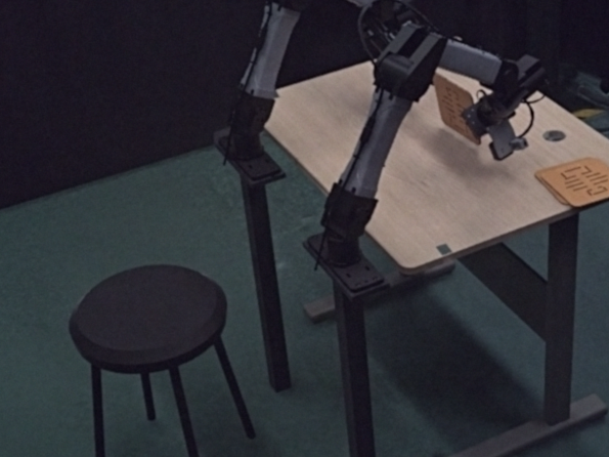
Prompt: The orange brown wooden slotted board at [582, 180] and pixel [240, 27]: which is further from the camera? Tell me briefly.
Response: pixel [240, 27]

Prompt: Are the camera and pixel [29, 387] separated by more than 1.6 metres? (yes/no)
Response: Yes

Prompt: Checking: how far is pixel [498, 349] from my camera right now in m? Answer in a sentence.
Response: It's about 3.10 metres away.

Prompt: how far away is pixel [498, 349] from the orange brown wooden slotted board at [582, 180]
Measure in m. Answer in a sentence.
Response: I get 0.75 metres.

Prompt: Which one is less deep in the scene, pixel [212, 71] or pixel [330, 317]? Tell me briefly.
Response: pixel [330, 317]

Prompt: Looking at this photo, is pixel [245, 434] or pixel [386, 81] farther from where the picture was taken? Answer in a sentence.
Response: I think pixel [245, 434].

